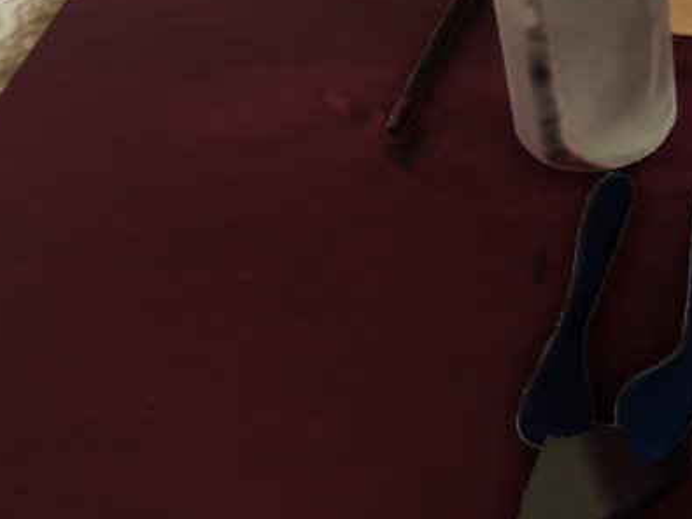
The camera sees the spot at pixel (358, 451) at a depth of 12.4 in.
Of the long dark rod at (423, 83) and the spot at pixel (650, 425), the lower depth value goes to the spot at pixel (650, 425).
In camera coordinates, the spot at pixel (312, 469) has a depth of 12.4 in.
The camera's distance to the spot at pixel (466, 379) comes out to 12.7 in.
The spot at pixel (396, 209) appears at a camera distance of 15.1 in.
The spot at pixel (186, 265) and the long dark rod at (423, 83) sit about 4.9 in from each other.
